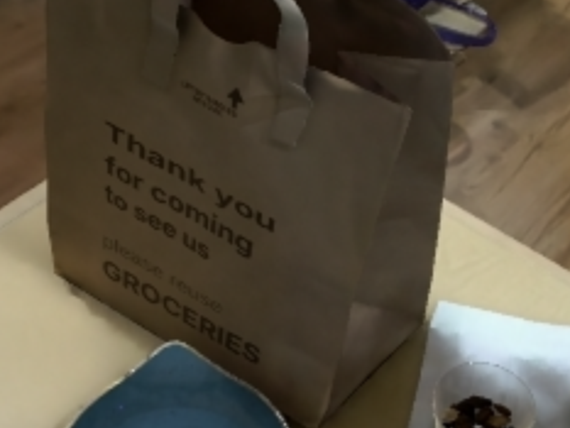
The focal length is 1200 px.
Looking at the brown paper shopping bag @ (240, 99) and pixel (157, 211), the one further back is pixel (157, 211).
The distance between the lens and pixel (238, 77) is 34.7 inches.
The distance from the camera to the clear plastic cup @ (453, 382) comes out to 40.9 inches.
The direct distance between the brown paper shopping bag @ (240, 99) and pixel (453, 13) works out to 68.0 inches.
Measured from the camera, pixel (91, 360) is 43.3 inches away.
